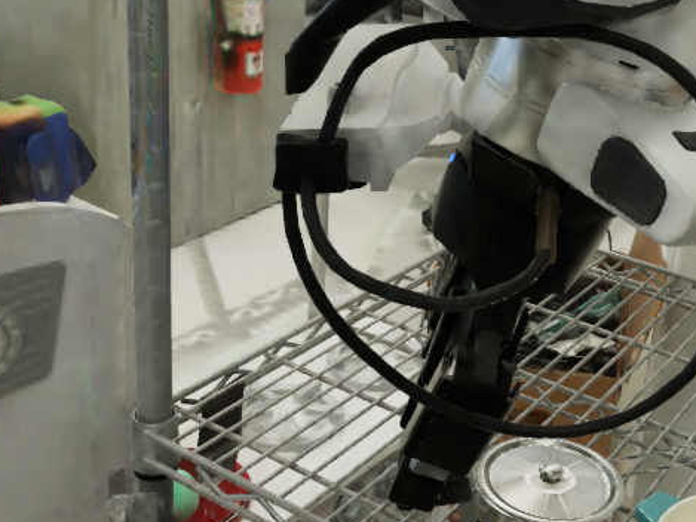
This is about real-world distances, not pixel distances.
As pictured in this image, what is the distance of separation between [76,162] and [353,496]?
1.173ft

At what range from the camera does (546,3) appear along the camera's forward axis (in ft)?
0.99

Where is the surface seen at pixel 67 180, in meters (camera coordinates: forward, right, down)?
(0.888, -0.221, -0.065)

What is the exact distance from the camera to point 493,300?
1.116 ft

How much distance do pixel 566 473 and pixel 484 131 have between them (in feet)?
1.26

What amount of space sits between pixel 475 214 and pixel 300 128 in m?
0.09

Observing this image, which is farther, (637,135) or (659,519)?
(659,519)

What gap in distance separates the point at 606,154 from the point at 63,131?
0.59 m

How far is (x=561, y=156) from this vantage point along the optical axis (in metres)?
0.39

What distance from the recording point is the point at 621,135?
368 mm

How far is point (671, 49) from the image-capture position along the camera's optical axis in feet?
1.22

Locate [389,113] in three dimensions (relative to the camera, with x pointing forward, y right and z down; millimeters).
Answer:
(381, 15, -52)

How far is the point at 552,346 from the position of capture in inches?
69.84

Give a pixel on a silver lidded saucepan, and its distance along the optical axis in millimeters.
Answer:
[514,467], 731 millimeters

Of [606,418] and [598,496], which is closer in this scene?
[606,418]

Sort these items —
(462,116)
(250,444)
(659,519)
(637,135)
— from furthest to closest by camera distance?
(250,444), (659,519), (462,116), (637,135)

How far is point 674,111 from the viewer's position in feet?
1.28

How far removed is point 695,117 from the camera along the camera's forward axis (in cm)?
39.6
